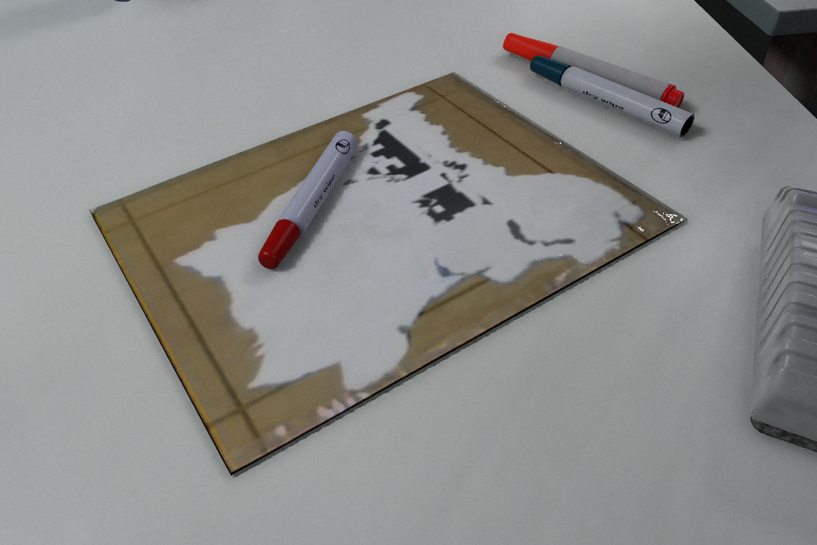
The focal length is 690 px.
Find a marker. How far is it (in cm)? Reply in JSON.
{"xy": [607, 93], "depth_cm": 48.2}
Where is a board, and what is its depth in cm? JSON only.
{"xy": [358, 286], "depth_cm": 37.3}
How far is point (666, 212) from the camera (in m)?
0.401
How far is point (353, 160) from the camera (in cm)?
46.1
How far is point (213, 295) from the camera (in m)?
0.375
